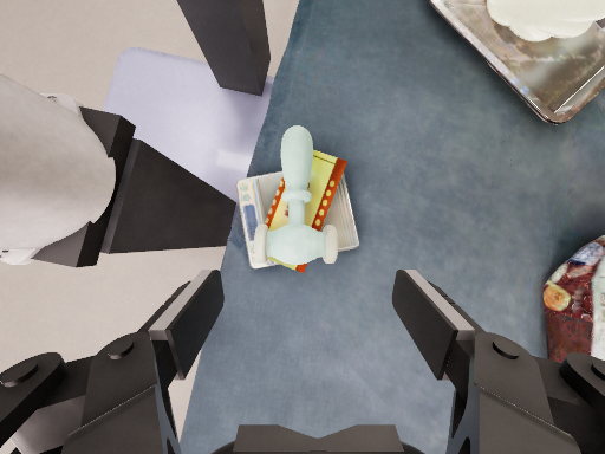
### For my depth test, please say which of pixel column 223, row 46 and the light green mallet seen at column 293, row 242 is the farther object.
Pixel column 223, row 46 is more distant.

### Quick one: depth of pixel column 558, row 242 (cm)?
Roughly 24.3cm.

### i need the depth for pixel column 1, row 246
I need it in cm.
I'd estimate 17.9cm.

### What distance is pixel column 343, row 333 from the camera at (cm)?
Roughly 22.8cm from the viewpoint.

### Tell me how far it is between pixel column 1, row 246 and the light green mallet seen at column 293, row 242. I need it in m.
I'd say 0.266m.

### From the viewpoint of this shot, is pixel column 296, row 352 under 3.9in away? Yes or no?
No

